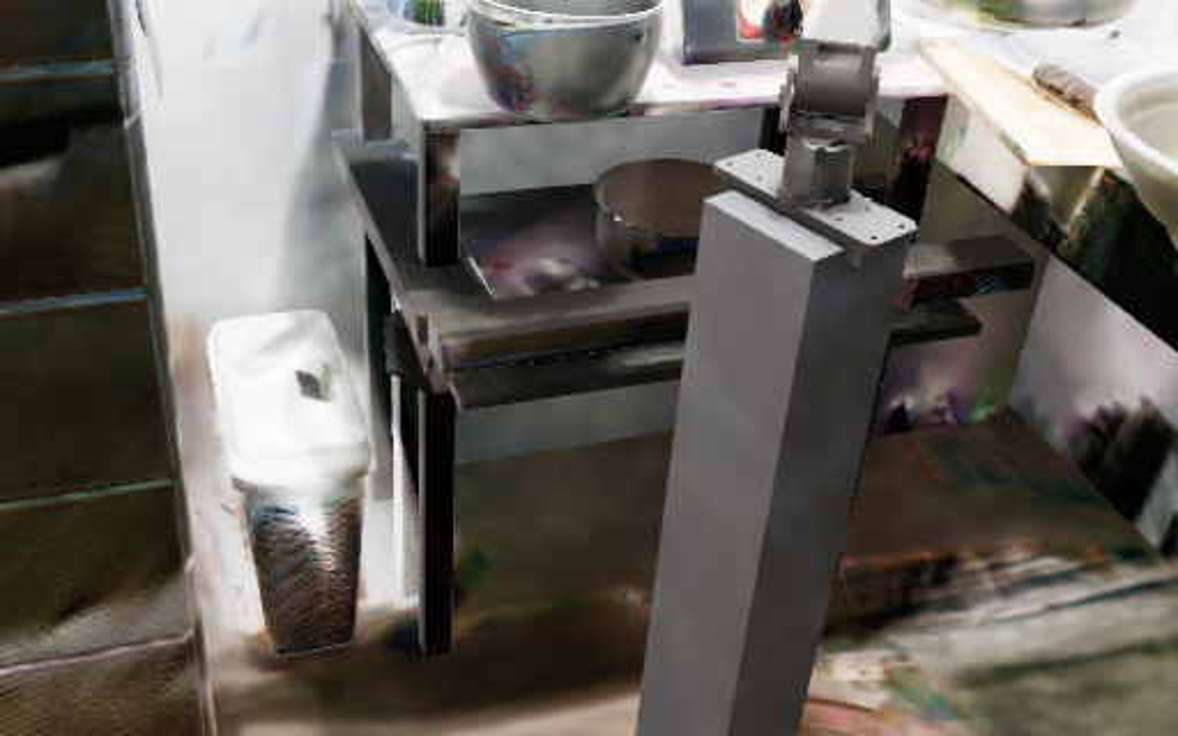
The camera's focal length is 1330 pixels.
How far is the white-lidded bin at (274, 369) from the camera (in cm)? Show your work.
True size ≈ 47.0 cm
Opposite edges: (276, 313), (333, 646)
Size in the image = √((333 - 276)² + (646 - 313)²) = 338 px
Distance = focal length · true size / size in the image = 1330 · 47.0 / 338 = 184.9 cm
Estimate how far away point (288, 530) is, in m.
1.693
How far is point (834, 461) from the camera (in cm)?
136.0
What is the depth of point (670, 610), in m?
1.509
